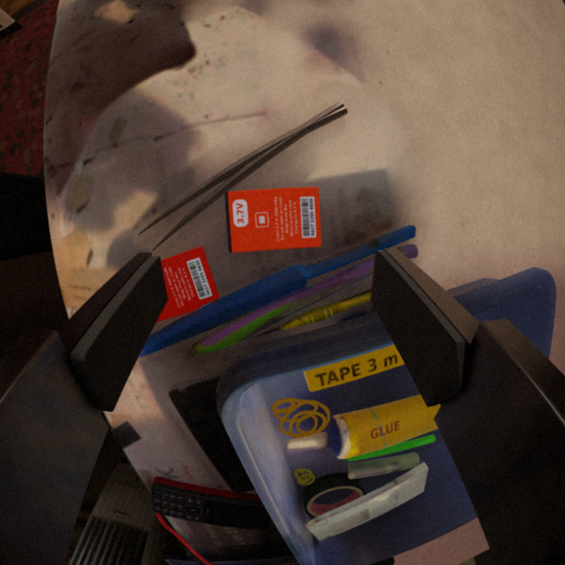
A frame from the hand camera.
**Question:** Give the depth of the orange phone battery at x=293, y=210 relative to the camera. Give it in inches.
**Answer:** 6.2 in.

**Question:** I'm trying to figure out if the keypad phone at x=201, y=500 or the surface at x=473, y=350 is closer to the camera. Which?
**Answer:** The surface at x=473, y=350.

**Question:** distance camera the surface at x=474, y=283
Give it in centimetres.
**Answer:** 16.8 cm.

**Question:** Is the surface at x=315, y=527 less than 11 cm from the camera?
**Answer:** No.

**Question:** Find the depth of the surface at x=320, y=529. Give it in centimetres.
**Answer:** 18.8 cm.

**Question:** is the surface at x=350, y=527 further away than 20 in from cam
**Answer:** No.

